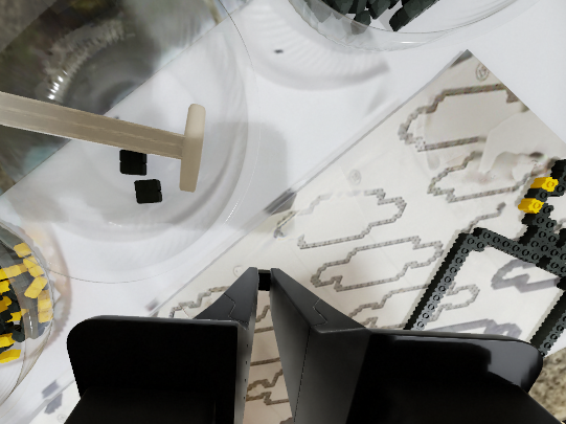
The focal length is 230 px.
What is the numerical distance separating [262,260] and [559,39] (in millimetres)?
232

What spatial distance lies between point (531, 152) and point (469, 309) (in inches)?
4.43

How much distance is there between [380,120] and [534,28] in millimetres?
103

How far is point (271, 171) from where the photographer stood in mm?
169

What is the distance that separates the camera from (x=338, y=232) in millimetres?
176

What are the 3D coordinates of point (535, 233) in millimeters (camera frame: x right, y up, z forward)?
(157, -19, 193)

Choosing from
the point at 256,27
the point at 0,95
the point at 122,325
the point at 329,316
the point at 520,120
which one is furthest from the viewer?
the point at 520,120

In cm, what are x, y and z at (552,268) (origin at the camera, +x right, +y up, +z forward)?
(17.2, -4.2, 19.7)

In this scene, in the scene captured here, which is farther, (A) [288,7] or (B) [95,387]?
(A) [288,7]

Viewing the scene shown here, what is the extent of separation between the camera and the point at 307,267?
174 millimetres

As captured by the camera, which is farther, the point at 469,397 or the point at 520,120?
the point at 520,120

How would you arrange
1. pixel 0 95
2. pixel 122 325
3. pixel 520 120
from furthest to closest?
1. pixel 520 120
2. pixel 0 95
3. pixel 122 325

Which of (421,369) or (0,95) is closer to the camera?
(421,369)

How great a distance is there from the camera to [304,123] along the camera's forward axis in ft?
0.56

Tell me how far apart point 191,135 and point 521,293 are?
255 mm

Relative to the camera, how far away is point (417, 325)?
7.20 inches

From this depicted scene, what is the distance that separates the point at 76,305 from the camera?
145mm

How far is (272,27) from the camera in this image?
0.17m

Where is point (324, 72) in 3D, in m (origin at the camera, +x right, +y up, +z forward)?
(0.020, 0.088, 0.172)

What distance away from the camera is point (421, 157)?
184mm

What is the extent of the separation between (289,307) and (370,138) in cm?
13.8

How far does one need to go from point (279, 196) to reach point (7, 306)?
0.22 m

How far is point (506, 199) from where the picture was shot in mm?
196
